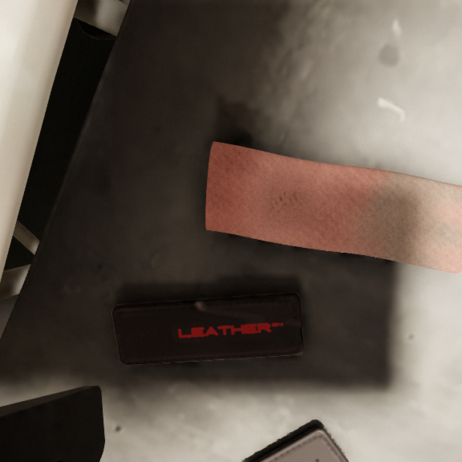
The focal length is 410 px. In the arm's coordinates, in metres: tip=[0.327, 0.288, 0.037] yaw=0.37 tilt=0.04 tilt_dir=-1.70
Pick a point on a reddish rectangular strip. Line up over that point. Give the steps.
Reddish rectangular strip: pixel (389, 199)
Going straight down, the gripper lands at: (300, 312)
Gap right in the image ≈ 0.027 m
Gap up in the image ≈ 0.039 m
Image right, in the arm's axes = (cos(yaw), sin(yaw)) = (cos(0.37), sin(0.37)) = (0.932, 0.362)
Image up, in the arm's axes = (-sin(yaw), cos(yaw)) = (-0.362, 0.932)
Move = gap right * image right + gap up * image up = 0.027 * (0.932, 0.362) + 0.039 * (-0.362, 0.932) = (0.011, 0.046) m
Target = tip + move = (0.327, 0.288) + (0.011, 0.046) = (0.338, 0.334) m
Distance to move = sqrt(0.011^2 + 0.046^2) = 0.047 m
Lined up before moving (within 0.02 m)? 0.047 >= 0.02, so no
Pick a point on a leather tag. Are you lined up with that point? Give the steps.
Leather tag: pixel (158, 323)
Going straight down, the gripper lands at: (300, 312)
Gap right in the image ≈ -0.049 m
Gap up in the image ≈ -0.005 m
Image right, in the arm's axes = (cos(yaw), sin(yaw)) = (cos(0.37), sin(0.37)) = (0.932, 0.362)
Image up, in the arm's axes = (-sin(yaw), cos(yaw)) = (-0.362, 0.932)
Move = gap right * image right + gap up * image up = -0.049 * (0.932, 0.362) + (-0.005) * (-0.362, 0.932) = (-0.044, -0.022) m
Target = tip + move = (0.327, 0.288) + (-0.044, -0.022) = (0.283, 0.266) m
Distance to move = sqrt((-0.044)^2 + (-0.022)^2) = 0.049 m
Lined up (within 0.02 m)? 0.049 >= 0.02, so no
